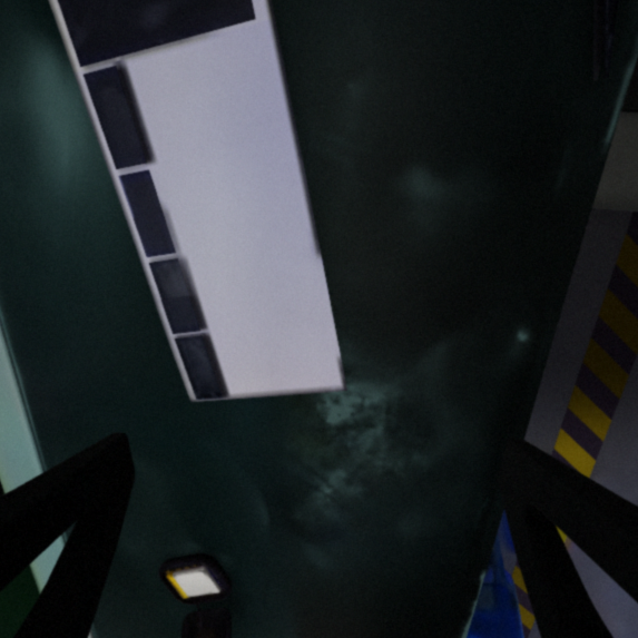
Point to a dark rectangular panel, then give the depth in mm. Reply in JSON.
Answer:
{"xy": [166, 285], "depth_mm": 245}

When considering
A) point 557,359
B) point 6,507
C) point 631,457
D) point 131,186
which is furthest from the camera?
point 631,457

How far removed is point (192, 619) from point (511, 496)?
1.062 feet

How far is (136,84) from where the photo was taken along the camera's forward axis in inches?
8.16

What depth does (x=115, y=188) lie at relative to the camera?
0.229m

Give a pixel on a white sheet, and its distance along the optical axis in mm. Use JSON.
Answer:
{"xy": [166, 69], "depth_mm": 203}

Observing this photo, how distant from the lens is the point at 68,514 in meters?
0.085

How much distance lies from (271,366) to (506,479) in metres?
0.161

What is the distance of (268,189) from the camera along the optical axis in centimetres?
21.7

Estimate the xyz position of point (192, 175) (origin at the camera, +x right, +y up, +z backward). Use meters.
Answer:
(-0.059, 0.067, -0.220)

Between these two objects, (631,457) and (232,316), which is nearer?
(232,316)

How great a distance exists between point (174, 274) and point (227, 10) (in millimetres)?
119

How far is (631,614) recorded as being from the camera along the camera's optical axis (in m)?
1.305

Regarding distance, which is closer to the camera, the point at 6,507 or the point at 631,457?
the point at 6,507

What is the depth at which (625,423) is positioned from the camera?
1071 millimetres

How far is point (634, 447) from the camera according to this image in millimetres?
1092

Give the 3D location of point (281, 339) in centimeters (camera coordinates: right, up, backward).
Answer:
(-2.0, -1.1, -24.7)

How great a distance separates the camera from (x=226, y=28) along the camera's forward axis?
0.193 metres

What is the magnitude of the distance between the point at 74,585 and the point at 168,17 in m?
0.204
